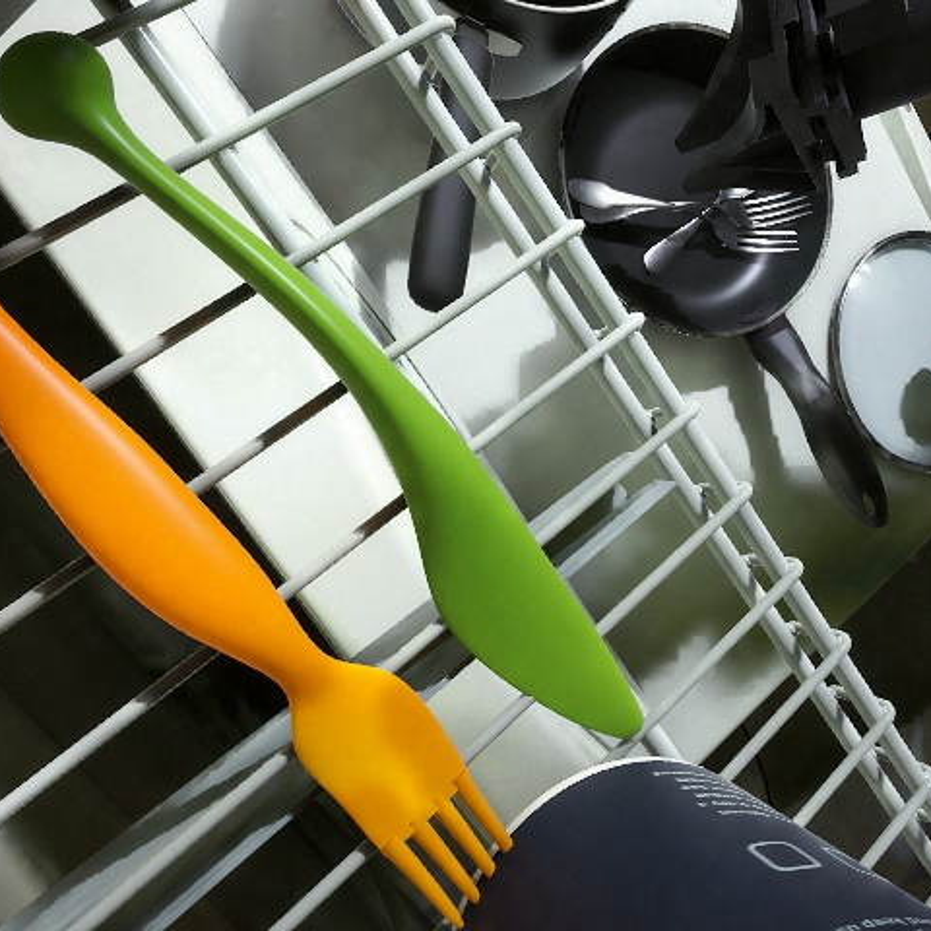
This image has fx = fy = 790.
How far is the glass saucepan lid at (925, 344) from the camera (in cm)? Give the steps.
Physical size ≈ 18.8 cm
Opposite edges: (925, 231), (925, 471)
Apparent size = 471 - 231 = 240 px
Distance = focal length · physical size / apparent size = 790 · 18.8 / 240 = 61.9 cm
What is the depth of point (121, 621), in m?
1.043
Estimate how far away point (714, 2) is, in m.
0.565
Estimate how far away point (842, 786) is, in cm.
172.7
